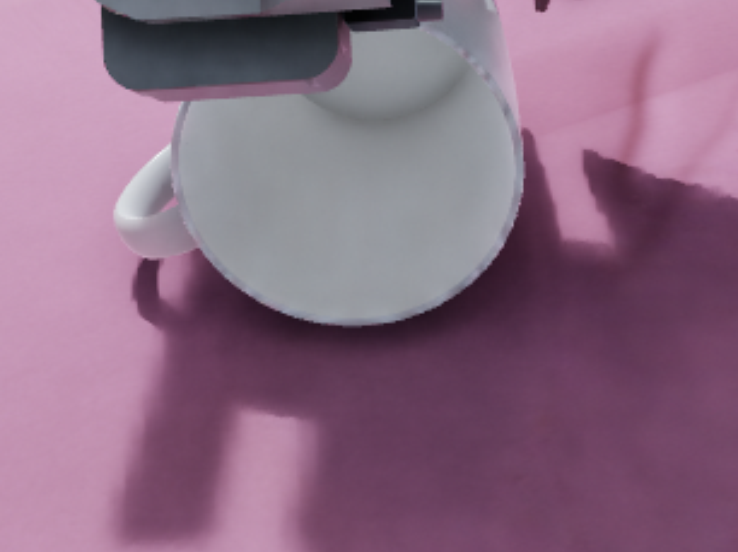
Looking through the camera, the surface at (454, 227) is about 16.2 inches away.
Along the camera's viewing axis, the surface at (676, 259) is 16.1 inches out.
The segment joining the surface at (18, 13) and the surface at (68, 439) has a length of 10.0 inches.
